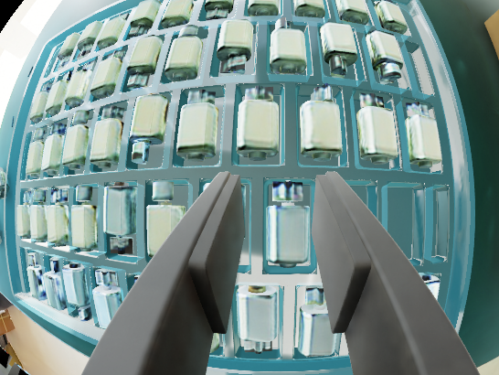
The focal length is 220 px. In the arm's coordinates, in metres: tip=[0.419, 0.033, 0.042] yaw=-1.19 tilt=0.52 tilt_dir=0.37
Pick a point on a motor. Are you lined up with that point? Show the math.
Motor: at (38, 145)
Where the gripper would land: (277, 207)
Offset right in the image ≈ -0.184 m
Offset up in the image ≈ 0.048 m
Image right, in the arm's axes = (cos(yaw), sin(yaw)) = (cos(-1.19), sin(-1.19)) = (0.372, -0.928)
Image up, in the arm's axes = (-sin(yaw), cos(yaw)) = (0.928, 0.372)
Move = offset right × image right + offset up × image up = -0.184 × (0.372, -0.928) + 0.048 × (0.928, 0.372) = (-0.024, 0.189) m
Goal = tip + move = (0.419, 0.033) + (-0.024, 0.189) = (0.395, 0.222) m
Distance to move = √((-0.024)² + 0.189²) = 0.191 m
Lined up (within 0.02 m)? 0.191 ≥ 0.02, so no
